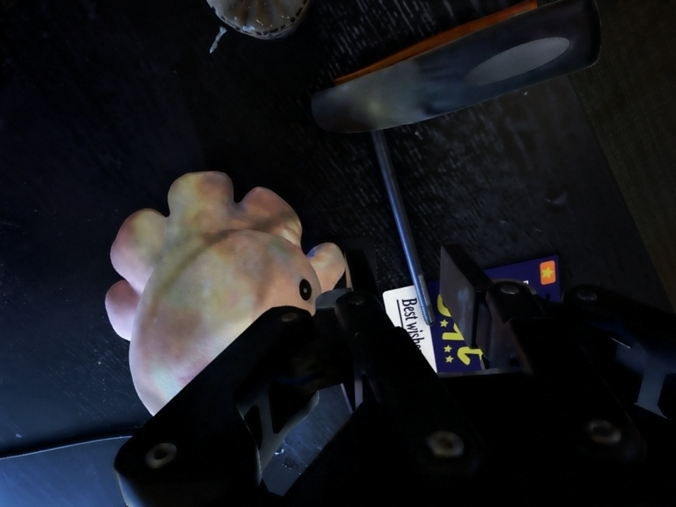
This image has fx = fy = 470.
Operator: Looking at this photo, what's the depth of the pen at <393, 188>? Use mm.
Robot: 316 millimetres.
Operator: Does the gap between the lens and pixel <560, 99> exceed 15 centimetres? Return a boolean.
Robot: True
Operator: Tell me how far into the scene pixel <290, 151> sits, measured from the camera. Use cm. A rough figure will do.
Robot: 31 centimetres.
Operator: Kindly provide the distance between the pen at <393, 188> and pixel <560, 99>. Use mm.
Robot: 122 millimetres.
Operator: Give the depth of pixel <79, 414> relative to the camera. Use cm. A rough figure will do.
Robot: 39 centimetres.
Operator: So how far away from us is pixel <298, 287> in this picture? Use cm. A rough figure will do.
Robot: 24 centimetres.
